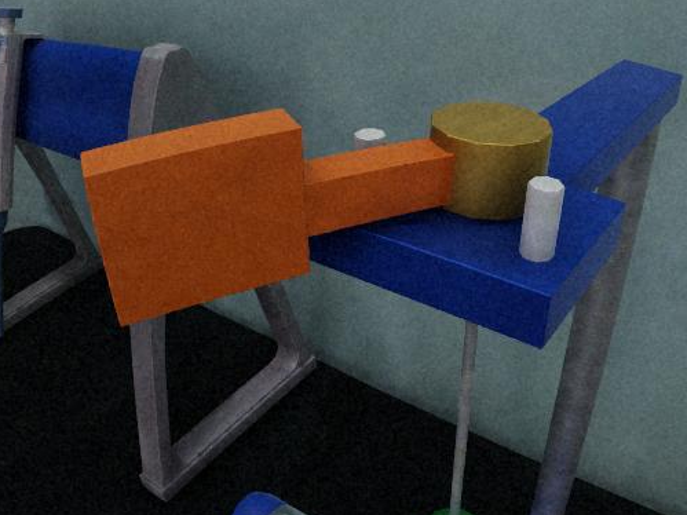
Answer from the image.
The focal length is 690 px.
**Question:** Looking at this photo, what's the depth of the stand at <194, 238>? (Unit: mm)
**Answer:** 95 mm

**Question:** Please report the distance between the lens and the spot at <33, 482>. (Unit: mm)
**Answer:** 451 mm

**Question:** depth from camera for the spot at <164, 7>
(Unit: mm)
**Answer:** 487 mm

**Question:** Which sits further from the lens, the spot at <421, 236> or the spot at <467, 75>?
**Answer:** The spot at <467, 75>

**Question:** the depth at the spot at <589, 39>? (Unit: mm)
**Answer:** 312 mm

**Question:** quick q: the spot at <245, 101> farther from cam than the spot at <649, 127>? Reply YES or NO.
**Answer:** YES

